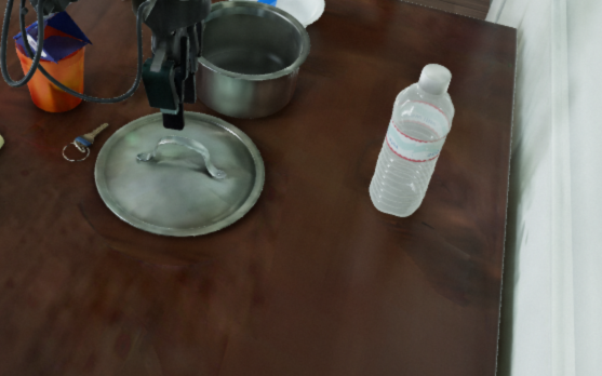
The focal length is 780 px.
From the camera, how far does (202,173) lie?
89.1 cm

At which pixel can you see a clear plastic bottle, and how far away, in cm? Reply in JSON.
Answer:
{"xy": [398, 176], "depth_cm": 84.6}

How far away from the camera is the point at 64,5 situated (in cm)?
66.7

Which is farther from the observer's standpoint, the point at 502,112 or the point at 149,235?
the point at 502,112

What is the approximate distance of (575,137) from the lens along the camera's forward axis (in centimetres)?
80.1

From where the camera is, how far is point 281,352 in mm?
763

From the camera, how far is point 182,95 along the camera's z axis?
777 mm

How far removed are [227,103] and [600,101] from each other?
1.410 feet

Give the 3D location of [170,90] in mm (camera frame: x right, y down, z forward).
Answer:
(-123, -92, 733)

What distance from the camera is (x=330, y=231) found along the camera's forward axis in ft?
2.86

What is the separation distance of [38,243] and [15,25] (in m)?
0.37

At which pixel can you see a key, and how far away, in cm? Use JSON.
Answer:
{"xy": [79, 141], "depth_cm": 90.5}

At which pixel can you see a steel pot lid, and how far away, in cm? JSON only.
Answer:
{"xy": [183, 182], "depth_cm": 87.8}

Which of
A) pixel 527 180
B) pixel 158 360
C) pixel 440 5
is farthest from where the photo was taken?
pixel 440 5

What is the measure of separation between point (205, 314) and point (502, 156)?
1.463 feet

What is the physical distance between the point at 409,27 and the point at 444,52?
0.229 feet

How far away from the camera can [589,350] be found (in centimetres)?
61.2

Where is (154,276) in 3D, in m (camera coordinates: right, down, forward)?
(-0.152, 0.091, 0.802)

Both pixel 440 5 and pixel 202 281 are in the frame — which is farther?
pixel 440 5

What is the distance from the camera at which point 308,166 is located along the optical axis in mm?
934
